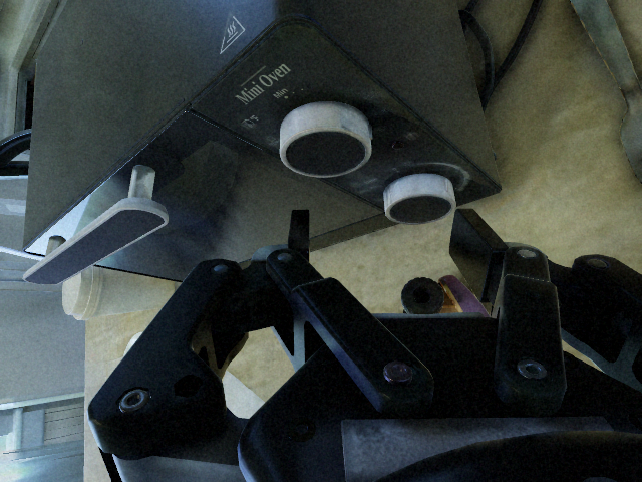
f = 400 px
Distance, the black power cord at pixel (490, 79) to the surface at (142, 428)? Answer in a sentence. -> The distance is about 30.5 cm.
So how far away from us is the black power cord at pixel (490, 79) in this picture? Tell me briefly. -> Close to 29.0 cm.
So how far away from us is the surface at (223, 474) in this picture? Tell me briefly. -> Roughly 7.4 cm from the viewpoint.
